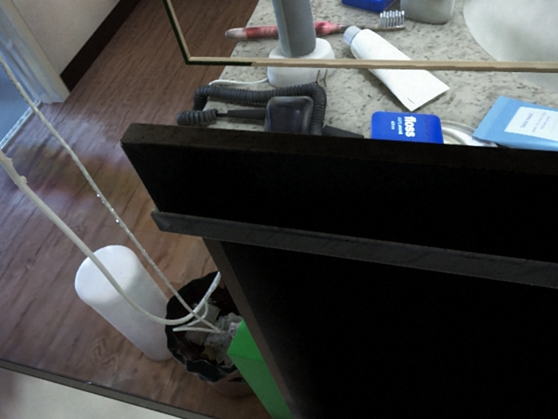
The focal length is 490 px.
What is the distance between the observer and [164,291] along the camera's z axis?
1.350 m

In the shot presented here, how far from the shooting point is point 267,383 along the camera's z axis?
0.838 m

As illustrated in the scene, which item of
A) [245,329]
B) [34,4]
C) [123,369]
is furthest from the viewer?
[34,4]

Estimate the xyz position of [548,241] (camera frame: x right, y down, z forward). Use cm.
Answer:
(15.9, 1.8, 29.5)

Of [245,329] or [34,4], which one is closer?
[245,329]

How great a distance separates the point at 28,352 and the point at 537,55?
4.409 feet

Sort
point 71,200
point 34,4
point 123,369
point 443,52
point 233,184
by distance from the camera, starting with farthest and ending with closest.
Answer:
point 34,4 > point 71,200 > point 123,369 > point 443,52 > point 233,184

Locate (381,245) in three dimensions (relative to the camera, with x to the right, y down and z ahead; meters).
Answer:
(0.071, 0.025, 0.342)

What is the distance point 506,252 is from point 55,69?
1992mm

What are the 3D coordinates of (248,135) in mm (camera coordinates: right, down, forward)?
(-19, -47, 306)

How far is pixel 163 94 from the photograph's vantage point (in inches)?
74.70

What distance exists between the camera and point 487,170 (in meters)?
0.261

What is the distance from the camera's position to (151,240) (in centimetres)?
146.6

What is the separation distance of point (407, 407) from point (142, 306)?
605 mm

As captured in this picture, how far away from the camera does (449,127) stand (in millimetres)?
385

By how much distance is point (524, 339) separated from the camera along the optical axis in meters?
0.405

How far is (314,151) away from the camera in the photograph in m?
0.289

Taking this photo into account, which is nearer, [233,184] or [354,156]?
[354,156]

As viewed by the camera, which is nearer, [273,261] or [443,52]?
[273,261]

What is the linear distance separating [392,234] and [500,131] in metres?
0.121

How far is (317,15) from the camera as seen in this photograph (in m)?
0.522

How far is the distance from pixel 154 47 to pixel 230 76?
1804mm

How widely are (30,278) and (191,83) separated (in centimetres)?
93.4
